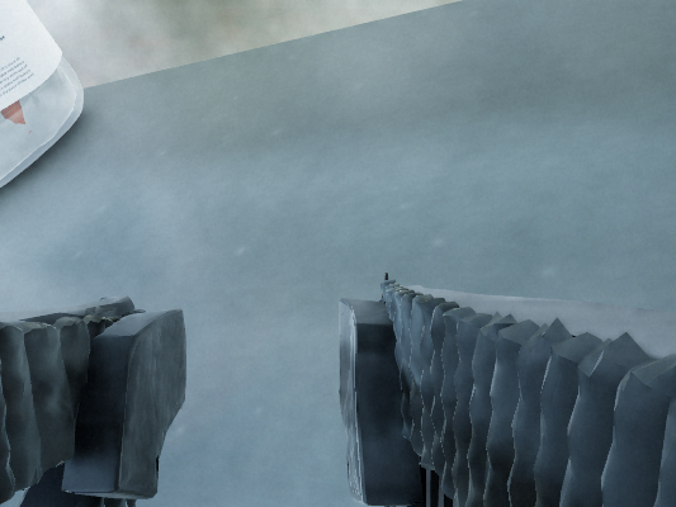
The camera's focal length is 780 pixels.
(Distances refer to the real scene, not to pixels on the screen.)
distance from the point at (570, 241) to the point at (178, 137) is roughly 25.5 cm
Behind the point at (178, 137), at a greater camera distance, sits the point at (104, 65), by 70.4 cm.
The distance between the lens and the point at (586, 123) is 27.7 cm.
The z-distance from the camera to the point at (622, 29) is 31.3 cm.
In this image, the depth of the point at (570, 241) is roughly 23.8 cm.
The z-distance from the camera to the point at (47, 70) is 48.3 cm.
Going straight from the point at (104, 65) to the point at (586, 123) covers 98.4 cm.
